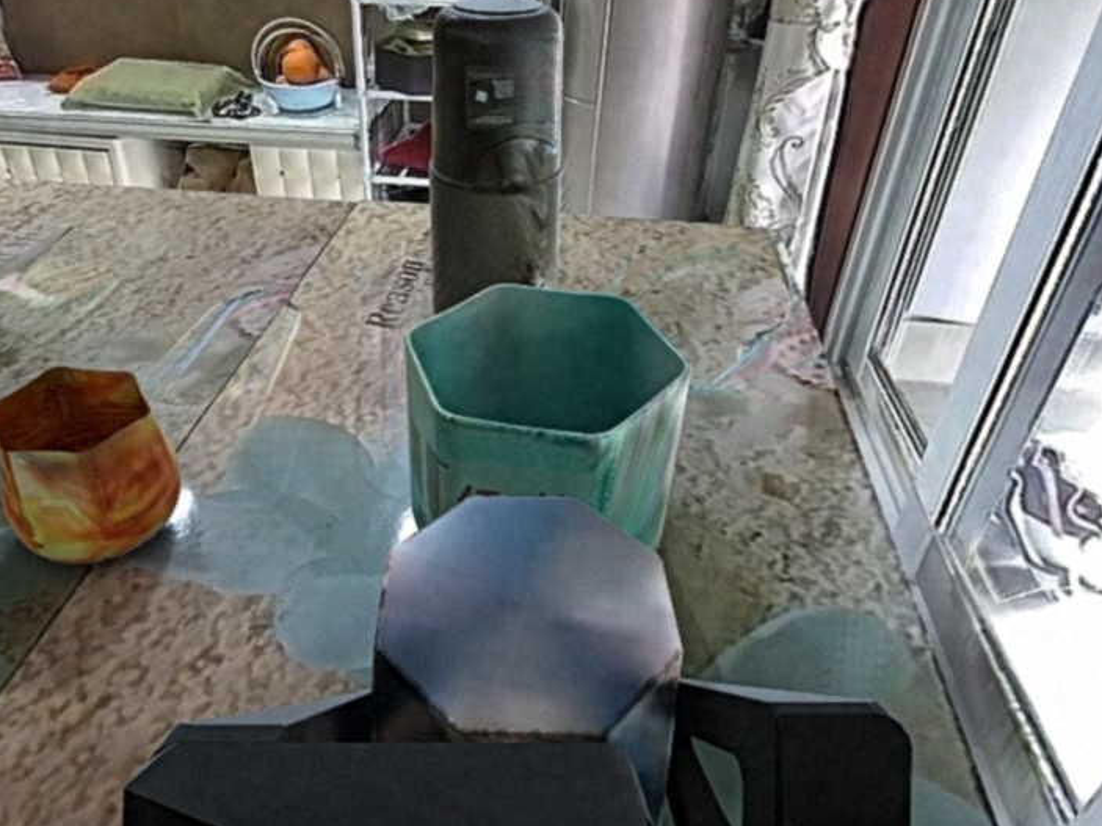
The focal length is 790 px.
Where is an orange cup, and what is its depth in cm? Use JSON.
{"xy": [76, 499], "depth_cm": 30.7}
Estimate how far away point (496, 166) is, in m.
0.422
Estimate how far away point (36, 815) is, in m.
0.245
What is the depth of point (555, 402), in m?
0.368
